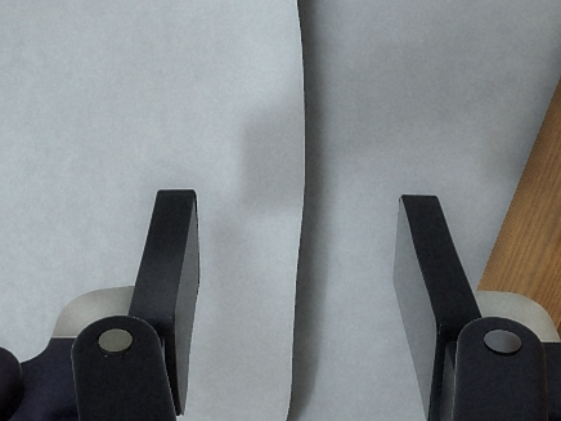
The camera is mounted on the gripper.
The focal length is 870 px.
Operator: On which side, left or right, of the fingers is the spot at (196, 393)? Return JSON.
Robot: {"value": "left"}
Operator: Estimate the gripper-frame move that brings the fingertips to the spot at (287, 148). Use inches. Return JSON. Count right and down and forward as positive.
Robot: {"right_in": -0.1, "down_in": -0.4, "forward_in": 0.6}
Operator: Along the gripper's forward direction, how far do the fingertips have left to the spot at (196, 393)? Use inches. Return JSON.
Robot: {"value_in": 0.7}
